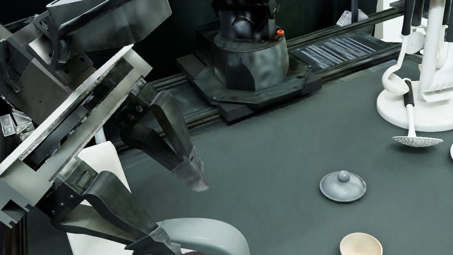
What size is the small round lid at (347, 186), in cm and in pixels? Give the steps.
True size: about 5.8 cm
Endpoints: (319, 186), (366, 186)
Apparent size = 366 - 319 = 47 px
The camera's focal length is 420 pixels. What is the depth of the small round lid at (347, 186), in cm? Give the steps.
Depth = focal length * true size / apparent size = 420 * 5.8 / 47 = 51.8 cm
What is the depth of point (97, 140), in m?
0.47
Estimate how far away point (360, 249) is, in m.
0.46
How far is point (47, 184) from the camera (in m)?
0.22
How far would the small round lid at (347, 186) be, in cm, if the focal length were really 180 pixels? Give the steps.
Depth = focal length * true size / apparent size = 180 * 5.8 / 47 = 22.2 cm
